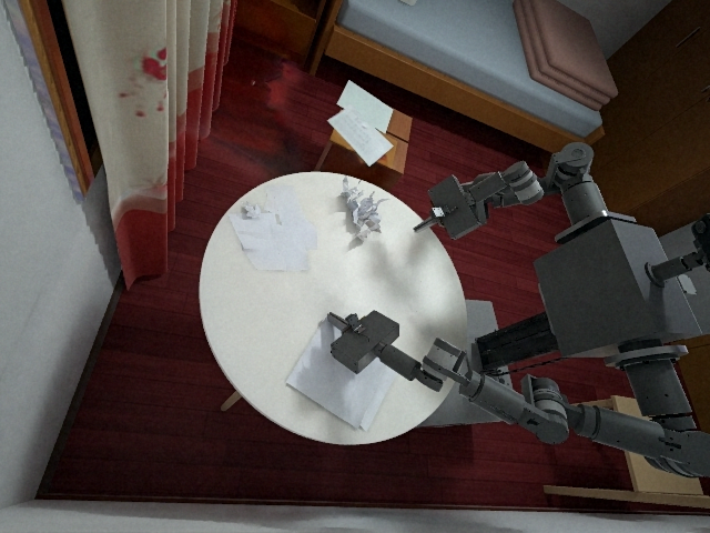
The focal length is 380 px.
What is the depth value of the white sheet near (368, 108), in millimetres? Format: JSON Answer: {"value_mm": 1910}
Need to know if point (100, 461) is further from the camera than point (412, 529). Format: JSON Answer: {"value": true}
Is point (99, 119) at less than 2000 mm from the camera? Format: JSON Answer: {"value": true}
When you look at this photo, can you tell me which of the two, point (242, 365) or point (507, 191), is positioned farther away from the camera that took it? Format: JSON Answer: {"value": "point (507, 191)"}
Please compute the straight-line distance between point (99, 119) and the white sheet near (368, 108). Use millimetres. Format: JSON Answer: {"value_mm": 1362}
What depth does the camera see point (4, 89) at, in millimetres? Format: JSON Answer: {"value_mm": 565}
